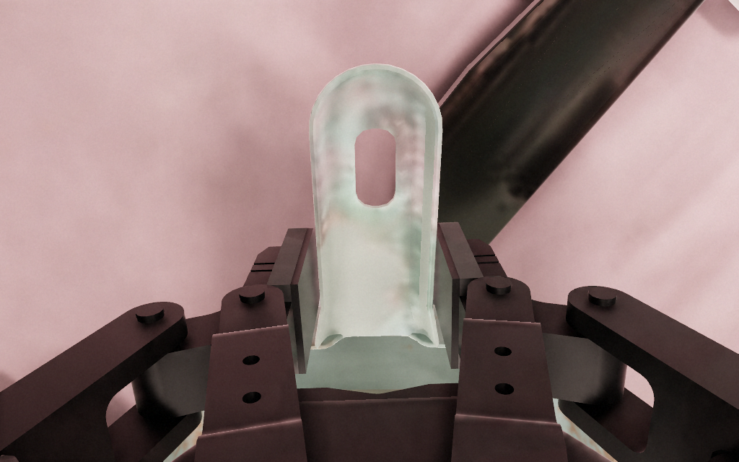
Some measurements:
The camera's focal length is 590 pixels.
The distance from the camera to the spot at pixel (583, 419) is eleven centimetres.
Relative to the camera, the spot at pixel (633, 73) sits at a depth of twenty-one centimetres.
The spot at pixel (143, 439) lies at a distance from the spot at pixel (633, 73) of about nineteen centimetres.
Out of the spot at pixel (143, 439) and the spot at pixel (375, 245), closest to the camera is the spot at pixel (143, 439).
